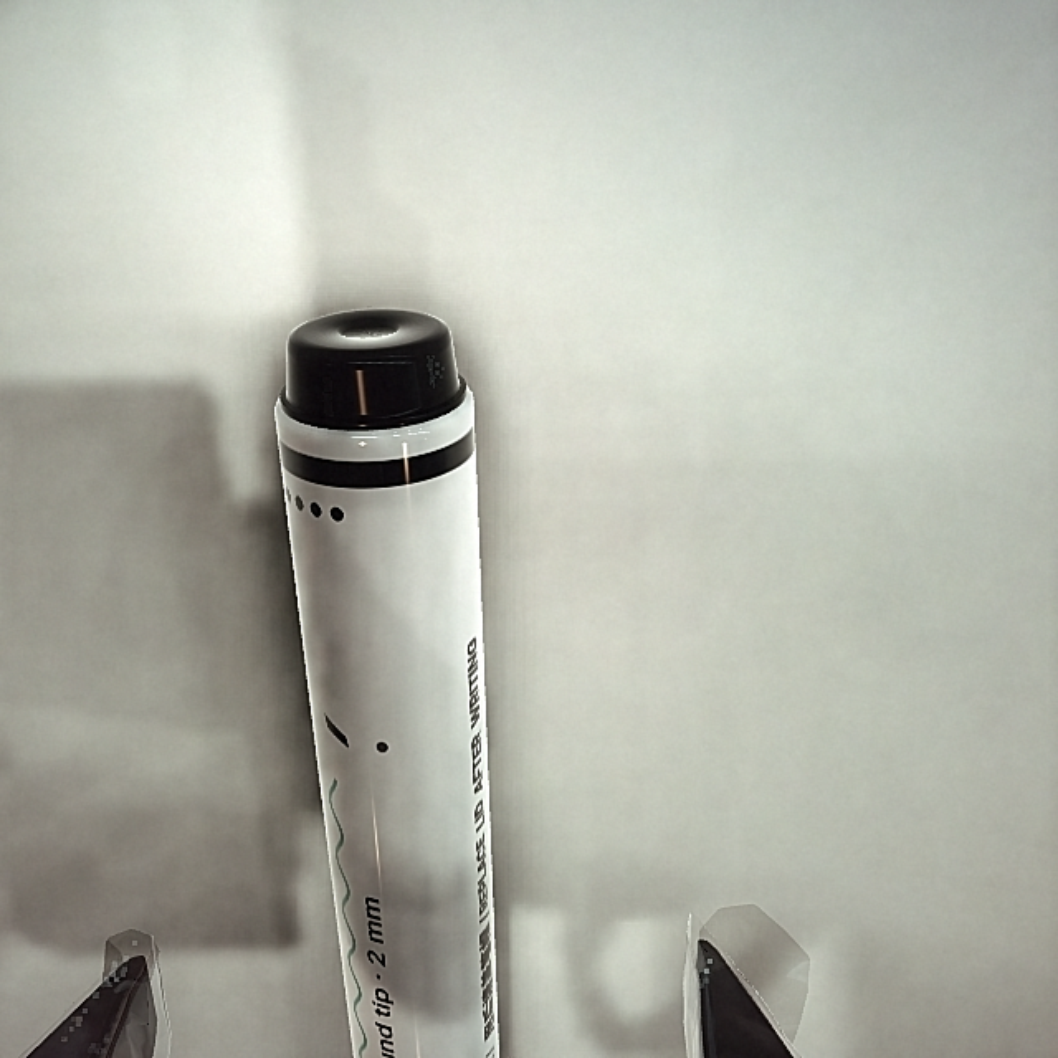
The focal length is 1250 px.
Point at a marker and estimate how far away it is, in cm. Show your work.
Location: (425, 749)
Opposite edges: (307, 686), (484, 679)
Apparent span = √((484 − 307)² + (686 − 679)²) = 177 px
Physical span ≈ 1.5 cm
Depth = focal length × physical span ÷ apparent span = 1250 × 1.5 ÷ 177 = 10.6 cm
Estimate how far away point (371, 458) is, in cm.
9.2
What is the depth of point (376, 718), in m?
0.102
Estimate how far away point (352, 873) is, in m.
0.111
